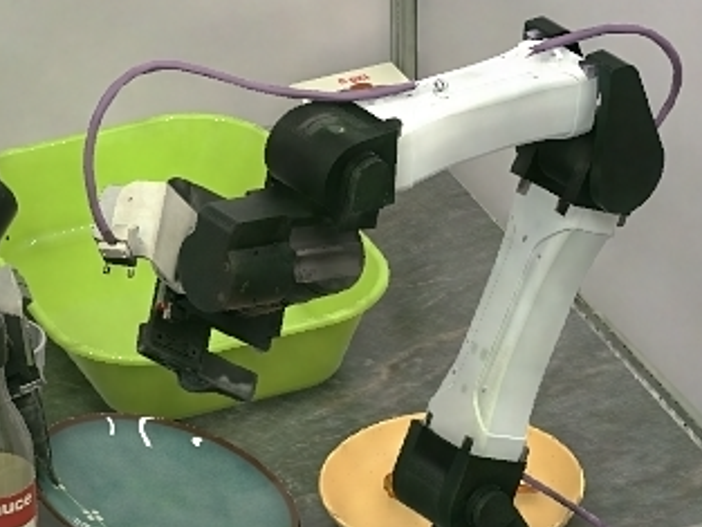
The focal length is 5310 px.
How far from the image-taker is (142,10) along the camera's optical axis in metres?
4.476

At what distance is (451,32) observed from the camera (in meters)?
4.484

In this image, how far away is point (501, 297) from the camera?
3775 mm

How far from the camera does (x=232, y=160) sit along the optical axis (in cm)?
438.5

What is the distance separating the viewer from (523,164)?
3.771 metres

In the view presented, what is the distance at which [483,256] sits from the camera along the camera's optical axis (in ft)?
14.266

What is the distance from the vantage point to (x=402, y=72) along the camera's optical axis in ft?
14.952

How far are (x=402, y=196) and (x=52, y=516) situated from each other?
0.555m

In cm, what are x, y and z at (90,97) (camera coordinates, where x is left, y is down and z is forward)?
(22.0, -14.1, 449.6)

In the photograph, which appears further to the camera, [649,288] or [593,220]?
[649,288]

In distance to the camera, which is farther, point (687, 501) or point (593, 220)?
point (687, 501)

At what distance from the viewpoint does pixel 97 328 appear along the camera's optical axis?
13.953 ft

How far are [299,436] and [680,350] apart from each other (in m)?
0.321

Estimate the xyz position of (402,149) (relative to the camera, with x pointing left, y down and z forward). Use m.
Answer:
(-0.035, -0.078, 3.603)

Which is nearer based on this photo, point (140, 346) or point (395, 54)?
point (140, 346)

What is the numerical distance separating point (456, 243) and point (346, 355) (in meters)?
0.197

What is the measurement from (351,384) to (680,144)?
1.058 ft

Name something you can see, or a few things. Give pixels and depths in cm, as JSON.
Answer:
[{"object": "sauce bottle", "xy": [5, 492], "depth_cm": 382.2}, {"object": "teal plate", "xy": [151, 465], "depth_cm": 403.5}]
